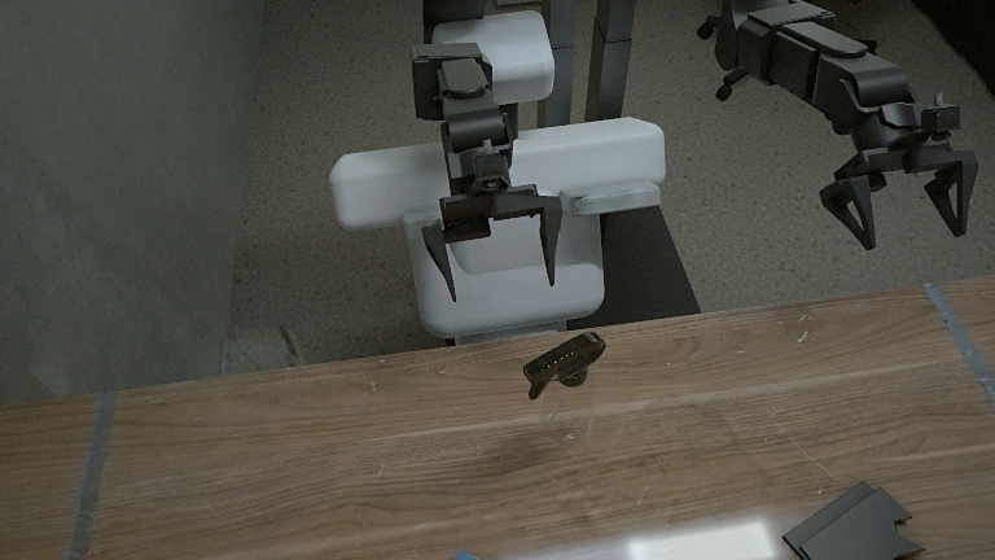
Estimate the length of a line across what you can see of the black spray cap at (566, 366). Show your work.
Actual span: about 8.4 cm
Endpoints: (531, 386), (606, 344)
Apparent span = sqrt((606 - 531)^2 + (386 - 344)^2) = 86 px
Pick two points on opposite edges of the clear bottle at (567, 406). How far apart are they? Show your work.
Actual span: about 5.7 cm
Endpoints: (540, 404), (594, 408)
Apparent span = sqrt((594 - 540)^2 + (408 - 404)^2) = 54 px
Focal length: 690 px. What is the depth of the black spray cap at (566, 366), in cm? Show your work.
Depth = focal length * actual span / apparent span = 690 * 8.4 / 86 = 67.4 cm
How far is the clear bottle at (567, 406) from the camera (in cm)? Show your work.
Depth = focal length * actual span / apparent span = 690 * 5.7 / 54 = 72.8 cm
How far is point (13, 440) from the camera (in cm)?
80.8
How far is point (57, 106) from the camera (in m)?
1.23
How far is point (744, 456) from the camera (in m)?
0.77
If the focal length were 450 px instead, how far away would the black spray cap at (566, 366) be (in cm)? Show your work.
Depth = focal length * actual span / apparent span = 450 * 8.4 / 86 = 44.0 cm
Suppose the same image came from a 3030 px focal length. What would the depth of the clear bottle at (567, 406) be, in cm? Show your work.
Depth = focal length * actual span / apparent span = 3030 * 5.7 / 54 = 319.8 cm
